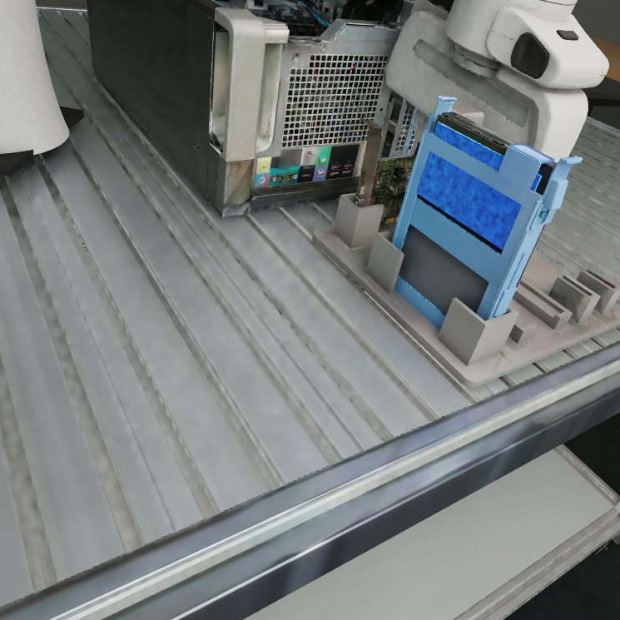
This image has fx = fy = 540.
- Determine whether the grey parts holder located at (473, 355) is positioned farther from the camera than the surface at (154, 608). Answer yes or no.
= Yes
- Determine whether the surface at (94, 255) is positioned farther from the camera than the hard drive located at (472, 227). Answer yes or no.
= Yes
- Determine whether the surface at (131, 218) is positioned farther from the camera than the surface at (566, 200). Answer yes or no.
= No
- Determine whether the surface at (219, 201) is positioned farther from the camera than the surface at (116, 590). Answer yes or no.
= Yes
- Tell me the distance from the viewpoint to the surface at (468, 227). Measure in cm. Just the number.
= 38.6
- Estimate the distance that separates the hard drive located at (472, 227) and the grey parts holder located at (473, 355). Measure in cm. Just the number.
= 9.2
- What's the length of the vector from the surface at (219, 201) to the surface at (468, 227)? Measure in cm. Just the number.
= 24.6
